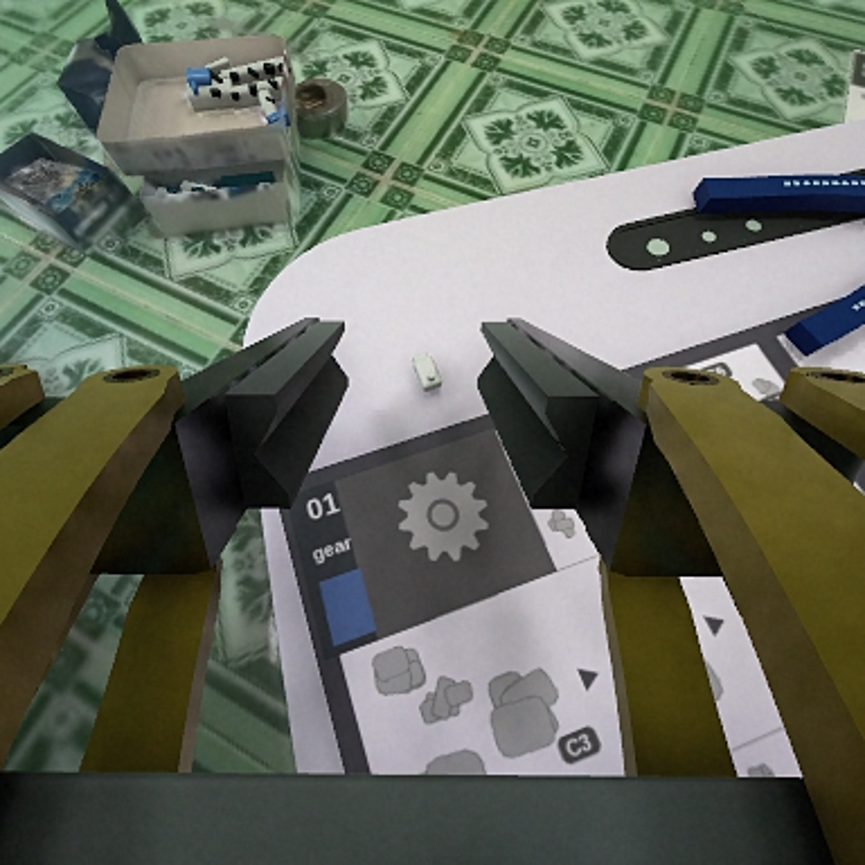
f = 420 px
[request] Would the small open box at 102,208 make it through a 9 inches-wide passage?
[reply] Yes.
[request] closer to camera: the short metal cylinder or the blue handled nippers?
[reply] The blue handled nippers.
